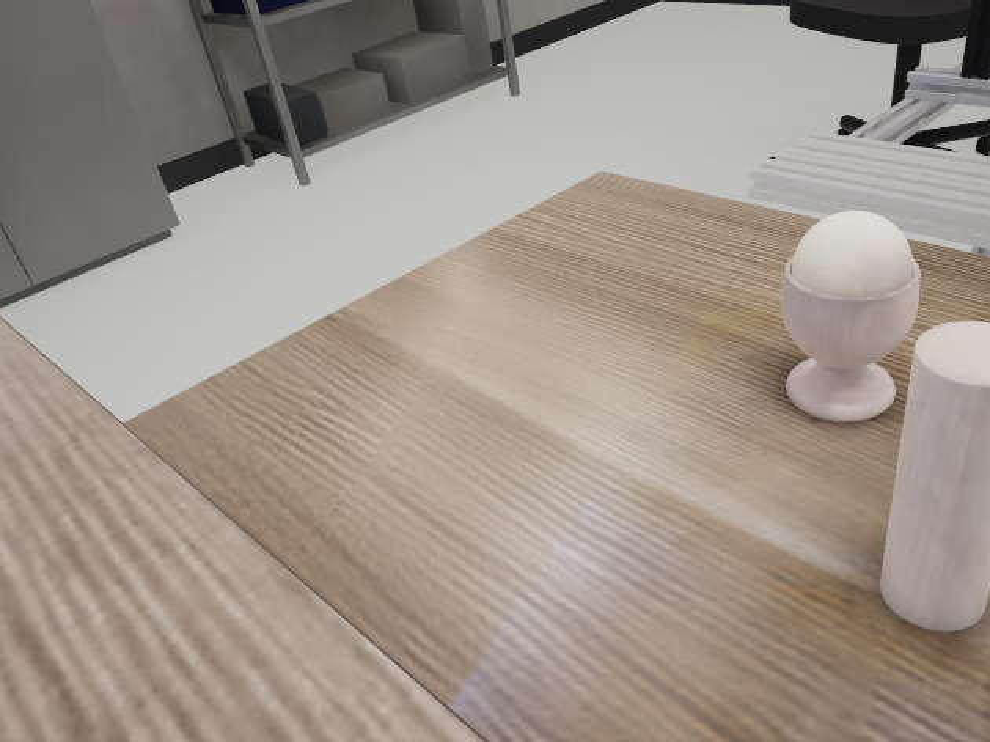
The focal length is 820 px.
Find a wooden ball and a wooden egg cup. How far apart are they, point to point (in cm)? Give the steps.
Wooden ball: at (880, 253), depth ≈ 29.2 cm
Wooden egg cup: at (822, 384), depth ≈ 33.5 cm
Offset in the image plane ≈ 4.7 cm
Depth offset = 33.5 - 29.2 = 4.3 cm
Total distance = sqrt(offset in the image plane^2 + depth offset^2) = sqrt(4.7^2 + 4.3^2) = 6.4 cm
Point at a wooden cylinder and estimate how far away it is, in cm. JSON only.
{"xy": [951, 389], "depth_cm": 20.1}
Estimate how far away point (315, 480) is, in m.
0.349
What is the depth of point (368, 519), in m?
0.324
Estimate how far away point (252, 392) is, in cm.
41.4
